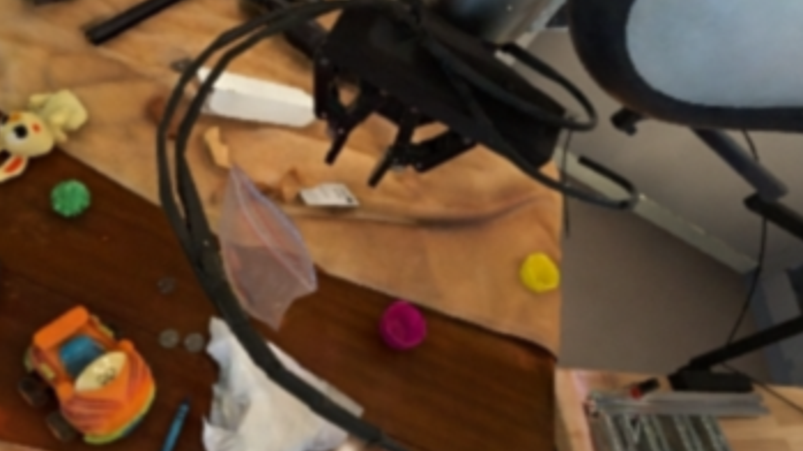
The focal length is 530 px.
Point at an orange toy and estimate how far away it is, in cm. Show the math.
Pixel: (77, 341)
Edges: (41, 330), (131, 428)
Size in pixels = √((131 − 41)² + (428 − 330)²) = 133 px
Physical size ≈ 12.2 cm
Distance from the camera = focal length × physical size / size in pixels = 530 × 12.2 / 133 = 48.6 cm
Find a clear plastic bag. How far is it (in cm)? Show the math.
Pixel: (270, 261)
Edges: (227, 184), (288, 305)
Size in pixels = √((288 − 227)² + (305 − 184)²) = 136 px
Physical size ≈ 15.3 cm
Distance from the camera = focal length × physical size / size in pixels = 530 × 15.3 / 136 = 59.6 cm
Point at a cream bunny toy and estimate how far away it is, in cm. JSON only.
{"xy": [60, 106], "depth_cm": 62.7}
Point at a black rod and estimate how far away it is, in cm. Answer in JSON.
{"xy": [134, 17], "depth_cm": 79.8}
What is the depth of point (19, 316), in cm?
53.4
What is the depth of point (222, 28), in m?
0.88
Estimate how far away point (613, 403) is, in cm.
82.8
